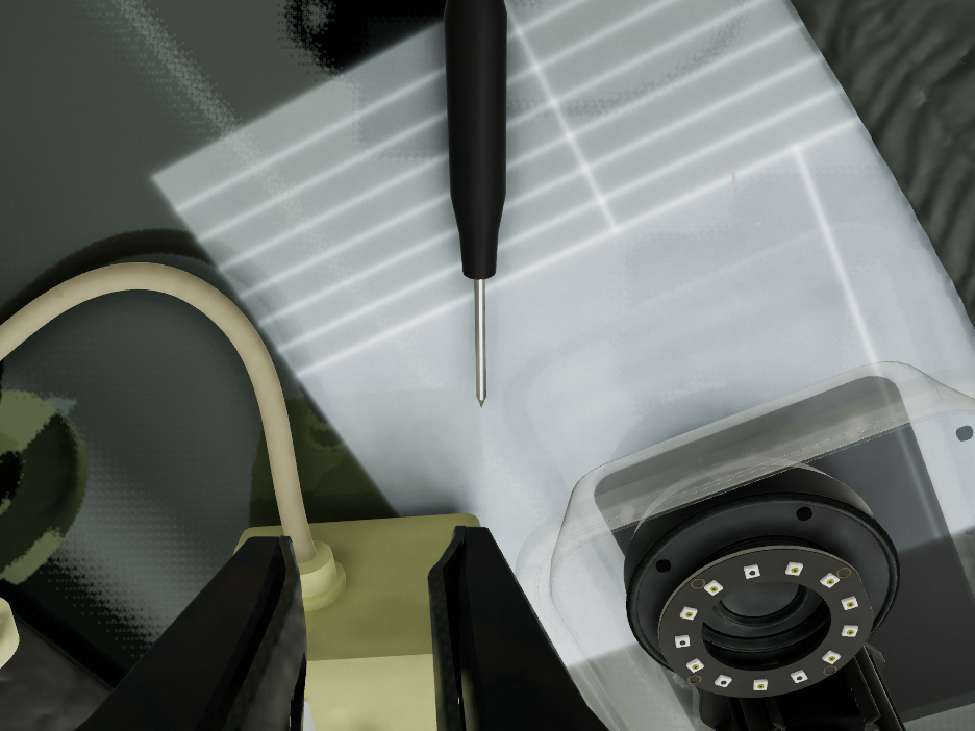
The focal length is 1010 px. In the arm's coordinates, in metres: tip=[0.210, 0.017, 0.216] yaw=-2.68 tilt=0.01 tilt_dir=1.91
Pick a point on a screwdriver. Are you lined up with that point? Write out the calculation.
Screwdriver: pixel (474, 22)
Going straight down, the gripper lands at: (414, 118)
Gap right in the picture ≈ 0.012 m
Gap up in the picture ≈ 0.025 m
Picture right, in the arm's axes = (cos(yaw), sin(yaw)) = (cos(-2.68), sin(-2.68)) = (-0.895, -0.445)
Picture up, in the arm's axes = (-sin(yaw), cos(yaw)) = (0.445, -0.895)
Move = gap right × picture right + gap up × picture up = 0.012 × (-0.895, -0.445) + 0.025 × (0.445, -0.895) = (0.000, -0.028) m
Goal = tip + move = (0.210, 0.017) + (0.000, -0.028) = (0.210, -0.011) m
Length of the move = √(0.000² + (-0.028)²) = 0.028 m
Lined up (within 0.02 m)? 0.028 ≥ 0.02, so no
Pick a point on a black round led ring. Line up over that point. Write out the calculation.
Black round led ring: pixel (819, 664)
Going straight down, the gripper lands at: (414, 118)
Gap right in the picture ≈ 0.112 m
Gap up in the picture ≈ -0.146 m
Picture right, in the arm's axes = (cos(yaw), sin(yaw)) = (cos(-2.68), sin(-2.68)) = (-0.895, -0.445)
Picture up, in the arm's axes = (-sin(yaw), cos(yaw)) = (0.445, -0.895)
Move = gap right × picture right + gap up × picture up = 0.112 × (-0.895, -0.445) + (-0.146) × (0.445, -0.895) = (-0.165, 0.081) m
Goal = tip + move = (0.210, 0.017) + (-0.165, 0.081) = (0.045, 0.098) m
Length of the move = √((-0.165)² + 0.081²) = 0.184 m
Already lined up (within 0.02 m)? 0.184 ≥ 0.02, so no
